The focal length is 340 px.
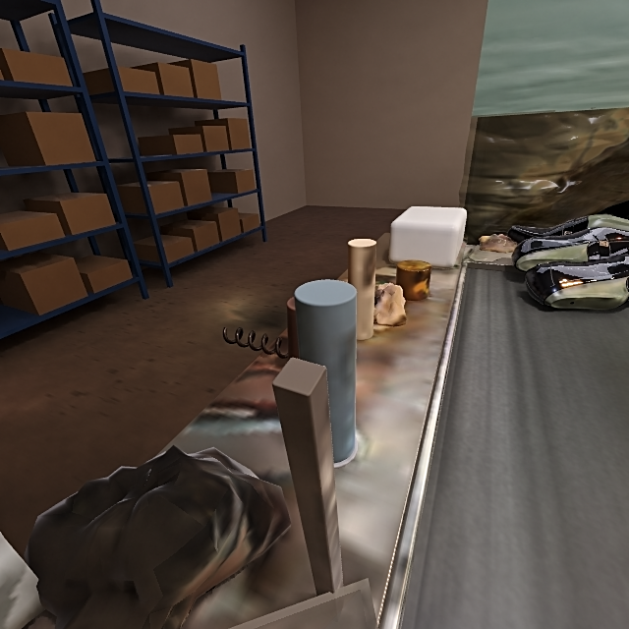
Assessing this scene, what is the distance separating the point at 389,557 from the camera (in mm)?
257

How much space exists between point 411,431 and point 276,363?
20.8cm

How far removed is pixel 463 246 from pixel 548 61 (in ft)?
1.44

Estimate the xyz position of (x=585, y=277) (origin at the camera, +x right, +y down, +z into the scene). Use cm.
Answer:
(46.6, -6.3, 58.6)

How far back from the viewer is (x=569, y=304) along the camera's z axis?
1.910ft

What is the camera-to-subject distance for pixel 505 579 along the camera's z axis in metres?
0.25

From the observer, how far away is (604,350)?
0.49m

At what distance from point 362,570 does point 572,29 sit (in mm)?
1082

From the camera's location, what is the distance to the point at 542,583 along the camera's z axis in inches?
9.62

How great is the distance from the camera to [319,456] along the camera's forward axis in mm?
118

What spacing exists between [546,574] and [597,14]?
103.6 cm

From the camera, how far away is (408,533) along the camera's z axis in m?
0.27

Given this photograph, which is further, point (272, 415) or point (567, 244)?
point (567, 244)

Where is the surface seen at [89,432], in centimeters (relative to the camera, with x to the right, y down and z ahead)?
(-89.9, 47.4, 136.3)

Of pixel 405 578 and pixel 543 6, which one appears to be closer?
pixel 405 578

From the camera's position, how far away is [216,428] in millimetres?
381

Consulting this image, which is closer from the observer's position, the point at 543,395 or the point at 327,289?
the point at 327,289
